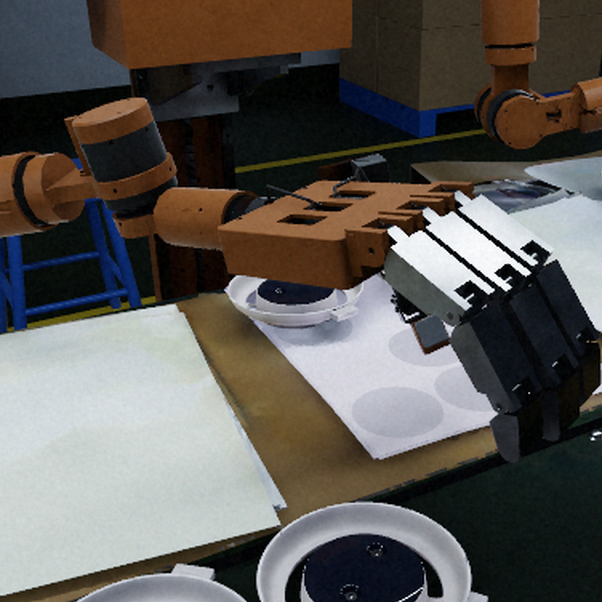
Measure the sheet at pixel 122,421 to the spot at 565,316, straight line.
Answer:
411 mm
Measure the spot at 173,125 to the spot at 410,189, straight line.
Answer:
818 mm
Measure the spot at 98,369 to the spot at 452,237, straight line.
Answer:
441 mm
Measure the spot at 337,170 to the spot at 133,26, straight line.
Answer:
430 mm
